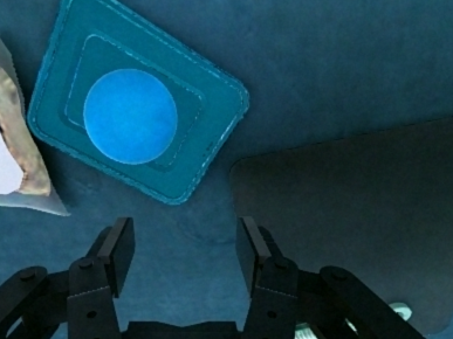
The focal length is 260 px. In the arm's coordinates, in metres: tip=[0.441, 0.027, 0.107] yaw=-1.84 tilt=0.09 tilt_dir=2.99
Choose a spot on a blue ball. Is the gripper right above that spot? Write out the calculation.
Blue ball: at (148, 115)
Spot straight below the gripper: (185, 165)
Offset right in the picture ≈ -0.022 m
Offset up in the picture ≈ 0.053 m
Picture right, in the arm's axes = (cos(yaw), sin(yaw)) = (cos(-1.84), sin(-1.84)) = (-0.266, -0.964)
Picture up, in the arm's axes = (-sin(yaw), cos(yaw)) = (0.964, -0.266)
Move = offset right · picture right + offset up · picture up = -0.022 · (-0.266, -0.964) + 0.053 · (0.964, -0.266) = (0.057, 0.007) m
Target = tip + move = (0.441, 0.027) + (0.057, 0.007) = (0.498, 0.034) m
Length of the move = √(0.057² + 0.007²) = 0.057 m
Lined up (within 0.02 m)? 0.057 ≥ 0.02, so no
